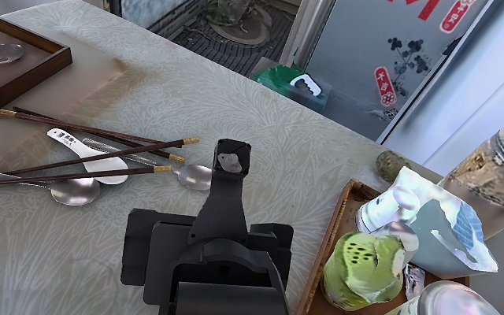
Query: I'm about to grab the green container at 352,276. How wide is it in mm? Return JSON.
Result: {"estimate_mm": 83}
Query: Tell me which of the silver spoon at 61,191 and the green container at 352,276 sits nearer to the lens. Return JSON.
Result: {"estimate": "green container"}
